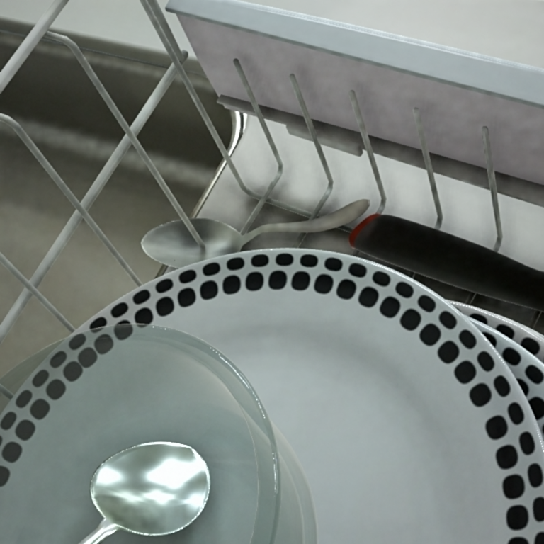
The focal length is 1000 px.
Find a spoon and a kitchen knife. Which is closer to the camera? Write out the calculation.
Spoon: at (166, 474), depth ≈ 42.2 cm
Kitchen knife: at (405, 251), depth ≈ 52.5 cm
Depths: 42.2 < 52.5
Closer to the camera: spoon
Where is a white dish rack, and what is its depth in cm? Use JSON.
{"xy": [396, 86], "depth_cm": 47.4}
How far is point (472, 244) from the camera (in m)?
0.520
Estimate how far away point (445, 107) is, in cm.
47.0
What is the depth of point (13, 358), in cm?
76.4
